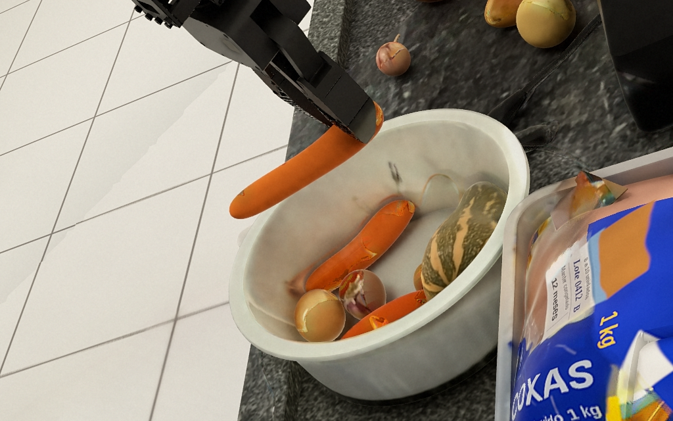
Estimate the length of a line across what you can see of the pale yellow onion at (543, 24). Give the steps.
Actual size ~ 5.3 cm
Endpoints: (516, 24), (575, 24)
Size in pixels = 575 - 516 = 59 px
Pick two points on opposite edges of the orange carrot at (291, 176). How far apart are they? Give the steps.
Actual size ~ 13.5 cm
Endpoints: (234, 218), (382, 112)
Size in pixels = sqrt((382 - 234)**2 + (218 - 112)**2) = 182 px
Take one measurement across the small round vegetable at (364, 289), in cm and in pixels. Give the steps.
Actual size ~ 3.6 cm
Endpoints: (342, 304), (380, 280)
Size in pixels = sqrt((380 - 342)**2 + (304 - 280)**2) = 45 px
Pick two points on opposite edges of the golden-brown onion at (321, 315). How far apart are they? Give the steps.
Actual size ~ 4.2 cm
Endpoints: (293, 315), (345, 315)
Size in pixels = 345 - 293 = 52 px
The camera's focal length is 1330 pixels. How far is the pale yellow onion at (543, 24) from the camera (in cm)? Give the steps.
Distance from the camera = focal length * actual size / size in pixels = 1330 * 5.3 / 59 = 119.5 cm
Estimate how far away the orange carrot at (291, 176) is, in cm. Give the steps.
Distance from the camera = focal length * actual size / size in pixels = 1330 * 13.5 / 182 = 98.7 cm
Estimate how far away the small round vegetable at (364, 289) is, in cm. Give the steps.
Distance from the camera = focal length * actual size / size in pixels = 1330 * 3.6 / 45 = 106.4 cm
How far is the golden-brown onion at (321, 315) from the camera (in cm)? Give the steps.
Distance from the camera = focal length * actual size / size in pixels = 1330 * 4.2 / 52 = 107.4 cm
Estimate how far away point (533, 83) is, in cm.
119.4
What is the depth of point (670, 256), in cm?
77.1
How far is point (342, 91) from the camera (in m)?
0.91
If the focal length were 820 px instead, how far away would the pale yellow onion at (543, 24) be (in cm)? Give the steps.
Distance from the camera = focal length * actual size / size in pixels = 820 * 5.3 / 59 = 73.7 cm
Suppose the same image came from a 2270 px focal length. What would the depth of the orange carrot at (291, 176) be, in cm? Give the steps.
Distance from the camera = focal length * actual size / size in pixels = 2270 * 13.5 / 182 = 168.4 cm
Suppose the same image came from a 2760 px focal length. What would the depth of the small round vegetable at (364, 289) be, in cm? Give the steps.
Distance from the camera = focal length * actual size / size in pixels = 2760 * 3.6 / 45 = 220.8 cm
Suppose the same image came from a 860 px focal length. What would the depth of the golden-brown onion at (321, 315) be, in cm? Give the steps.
Distance from the camera = focal length * actual size / size in pixels = 860 * 4.2 / 52 = 69.5 cm
